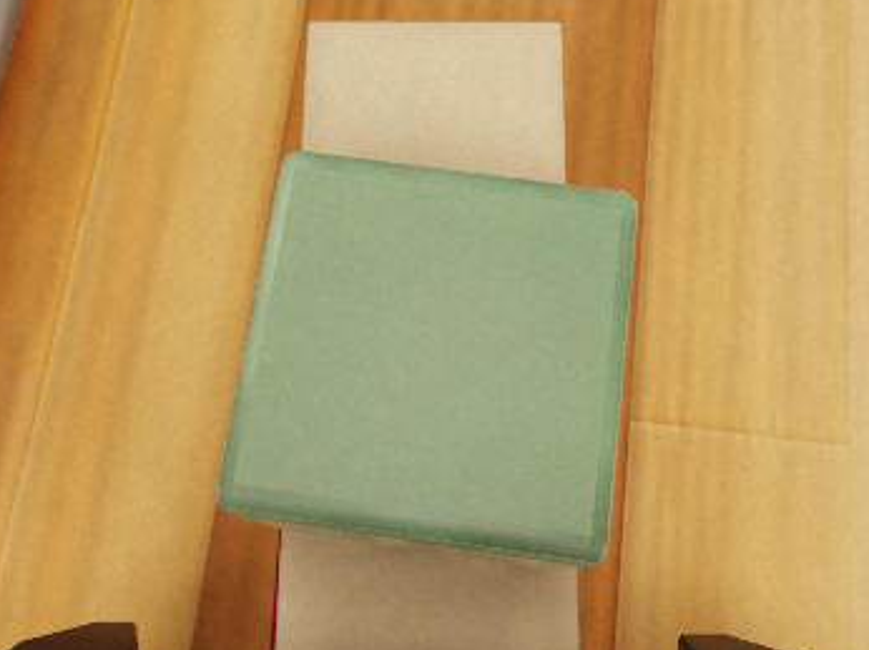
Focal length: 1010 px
Prompt: Camera-to-green block near (443,410) range, in centimetres? A rough figure will do. Format: JSON
Response: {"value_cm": 7}

Prompt: How far should the jaws open to grab the green block near (443,410), in centimetres? A rough figure will do. Format: JSON
Response: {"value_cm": 3}

